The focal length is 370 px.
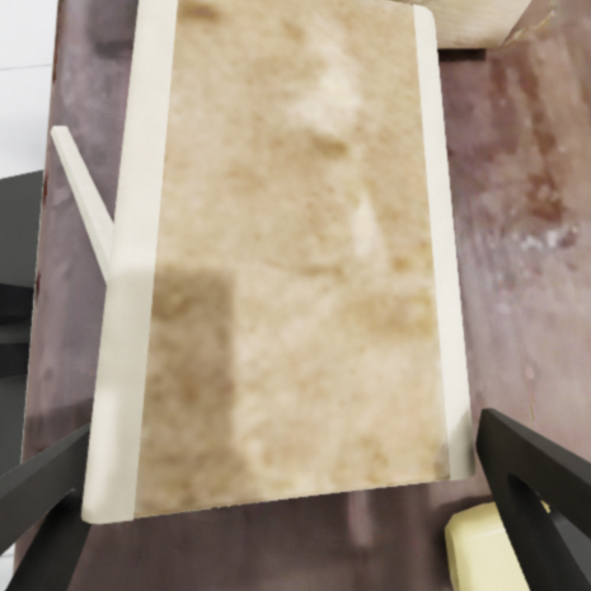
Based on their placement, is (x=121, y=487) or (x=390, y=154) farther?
(x=390, y=154)

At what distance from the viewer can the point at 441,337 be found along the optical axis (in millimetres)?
106

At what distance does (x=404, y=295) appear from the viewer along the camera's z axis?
4.12 inches

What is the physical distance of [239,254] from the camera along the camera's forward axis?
95 mm

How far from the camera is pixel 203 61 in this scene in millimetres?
97

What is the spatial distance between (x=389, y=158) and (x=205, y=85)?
5.7cm

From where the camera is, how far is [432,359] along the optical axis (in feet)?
0.344

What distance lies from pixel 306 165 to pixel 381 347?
5.4 centimetres

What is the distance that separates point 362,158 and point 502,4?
0.328 feet

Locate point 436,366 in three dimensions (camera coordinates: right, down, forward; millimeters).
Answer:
(39, 19, 105)

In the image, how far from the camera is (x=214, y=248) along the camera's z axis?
94mm

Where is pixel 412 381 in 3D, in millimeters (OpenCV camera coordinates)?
(32, 22, 103)

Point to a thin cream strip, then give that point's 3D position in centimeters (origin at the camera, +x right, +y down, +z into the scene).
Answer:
(66,150), at (-10.2, -6.6, 16.5)

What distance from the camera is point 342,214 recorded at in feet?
0.336

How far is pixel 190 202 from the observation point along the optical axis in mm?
93

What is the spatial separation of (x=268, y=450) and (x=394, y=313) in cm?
4.7

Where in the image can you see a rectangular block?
(285, 289)
